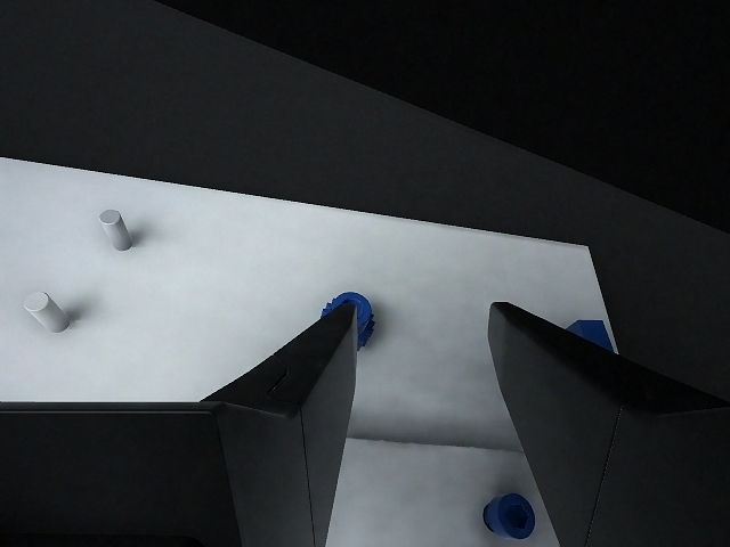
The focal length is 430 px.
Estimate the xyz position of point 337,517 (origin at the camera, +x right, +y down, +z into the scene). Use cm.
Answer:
(-0.9, 7.8, 13.8)

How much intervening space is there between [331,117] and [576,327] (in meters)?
0.179

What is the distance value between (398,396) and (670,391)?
123mm

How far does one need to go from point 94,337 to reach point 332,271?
9.8cm

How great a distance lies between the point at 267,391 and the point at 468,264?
16.9cm

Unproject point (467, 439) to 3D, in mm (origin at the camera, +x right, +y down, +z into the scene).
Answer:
(40, 66, 172)

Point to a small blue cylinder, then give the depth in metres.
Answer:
(501,511), 0.134 metres

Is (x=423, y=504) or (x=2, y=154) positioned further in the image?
(x=2, y=154)

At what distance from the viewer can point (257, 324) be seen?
180 mm

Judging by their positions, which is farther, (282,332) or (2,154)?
(2,154)

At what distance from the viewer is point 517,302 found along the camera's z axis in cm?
21.1

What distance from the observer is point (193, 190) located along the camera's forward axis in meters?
0.208

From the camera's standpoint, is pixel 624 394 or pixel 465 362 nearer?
pixel 624 394

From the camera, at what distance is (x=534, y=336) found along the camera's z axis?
0.083 meters

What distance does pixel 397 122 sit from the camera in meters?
0.272

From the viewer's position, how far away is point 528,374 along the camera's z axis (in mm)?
85

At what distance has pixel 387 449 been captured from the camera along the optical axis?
151 mm

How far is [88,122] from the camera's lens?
22.5 cm
